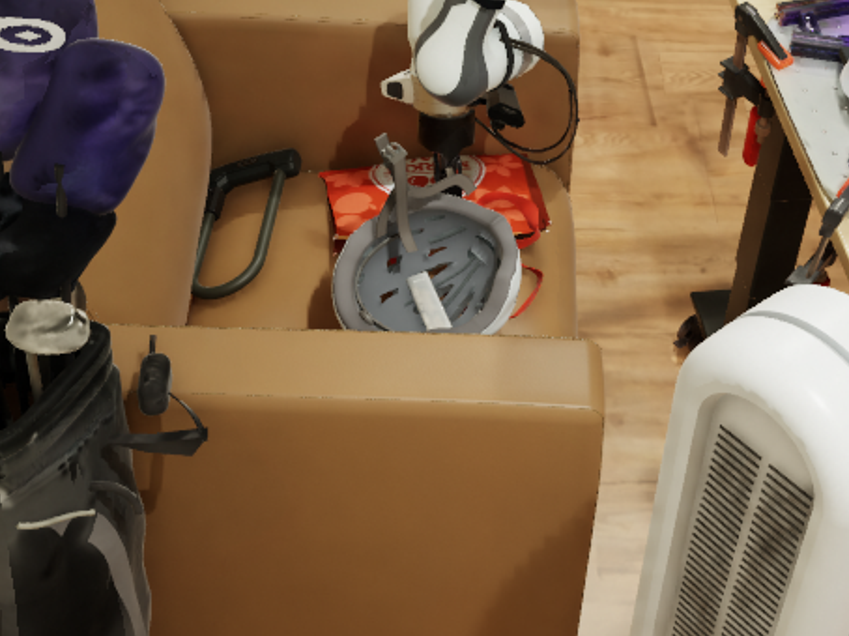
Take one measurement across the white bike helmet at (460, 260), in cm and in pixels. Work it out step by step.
Actual size ≈ 21.4 cm
Edge pixels: (357, 228), (519, 279)
Size in the image = √((519 − 357)² + (279 − 228)²) = 170 px
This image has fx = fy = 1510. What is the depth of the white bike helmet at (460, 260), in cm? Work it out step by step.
Depth = focal length × actual size / size in the image = 1510 × 21.4 / 170 = 190.1 cm
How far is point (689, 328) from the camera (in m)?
2.546
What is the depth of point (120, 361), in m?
1.585
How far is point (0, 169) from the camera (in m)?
1.416
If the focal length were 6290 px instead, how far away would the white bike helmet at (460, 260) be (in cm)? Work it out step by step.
Depth = focal length × actual size / size in the image = 6290 × 21.4 / 170 = 791.8 cm
